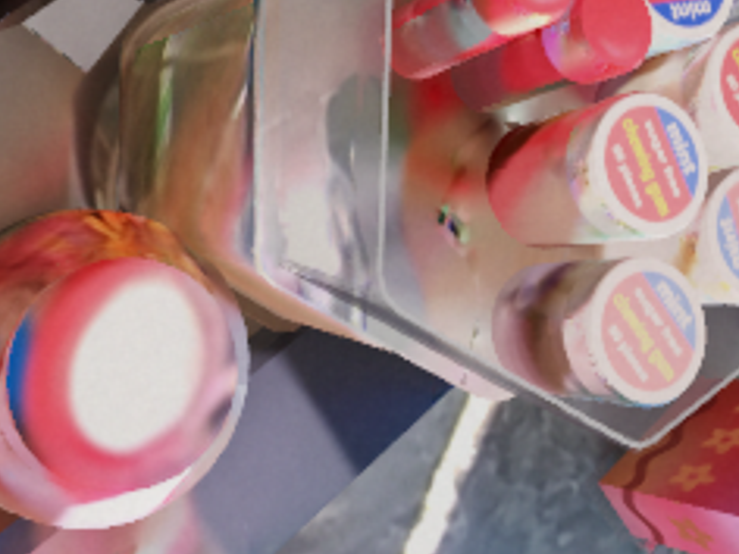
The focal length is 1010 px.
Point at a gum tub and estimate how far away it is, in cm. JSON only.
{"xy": [574, 317], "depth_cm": 34.2}
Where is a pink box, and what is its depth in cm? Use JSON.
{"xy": [693, 486], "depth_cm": 139.9}
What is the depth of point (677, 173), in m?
0.35
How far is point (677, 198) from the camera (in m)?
0.35
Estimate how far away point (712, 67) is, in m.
0.36
